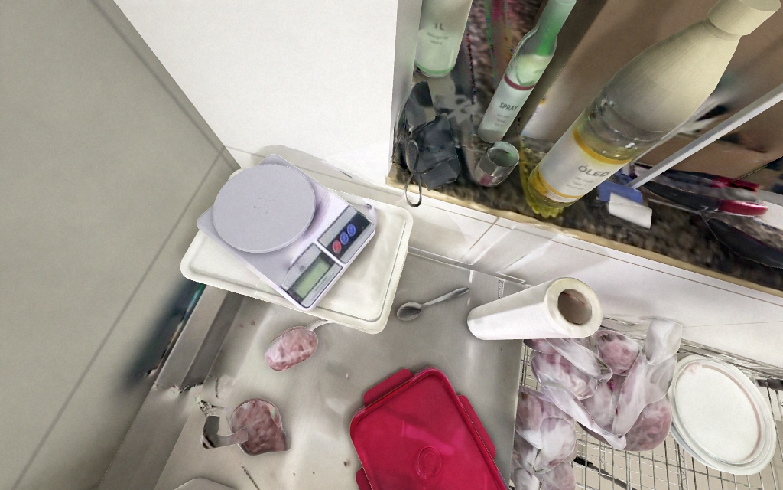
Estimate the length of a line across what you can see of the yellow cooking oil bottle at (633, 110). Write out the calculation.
Actual span ≈ 8.1 cm
Endpoints: (609, 80), (657, 141)
Span in the image = √((657 − 609)² + (141 − 80)²) = 78 px
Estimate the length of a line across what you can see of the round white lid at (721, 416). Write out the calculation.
Actual span ≈ 26.4 cm
Endpoints: (709, 466), (734, 366)
Span in the image = √((734 − 709)² + (466 − 366)²) = 103 px
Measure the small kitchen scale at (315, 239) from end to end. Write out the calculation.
Actual span ≈ 20.9 cm
Endpoints: (228, 180), (344, 271)
Span in the image = √((344 − 228)² + (271 − 180)²) = 147 px
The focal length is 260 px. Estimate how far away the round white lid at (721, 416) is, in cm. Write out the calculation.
Depth = focal length × actual span / span in the image = 260 × 26.4 / 103 = 66.6 cm
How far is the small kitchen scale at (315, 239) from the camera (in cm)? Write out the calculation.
Depth = focal length × actual span / span in the image = 260 × 20.9 / 147 = 37.0 cm
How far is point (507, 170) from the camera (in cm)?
39.2
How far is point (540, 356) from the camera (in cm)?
64.0
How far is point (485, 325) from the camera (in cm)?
49.8
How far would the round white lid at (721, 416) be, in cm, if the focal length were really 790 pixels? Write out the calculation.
Depth = focal length × actual span / span in the image = 790 × 26.4 / 103 = 202.5 cm
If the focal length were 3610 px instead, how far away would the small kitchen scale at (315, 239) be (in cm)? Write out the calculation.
Depth = focal length × actual span / span in the image = 3610 × 20.9 / 147 = 513.3 cm
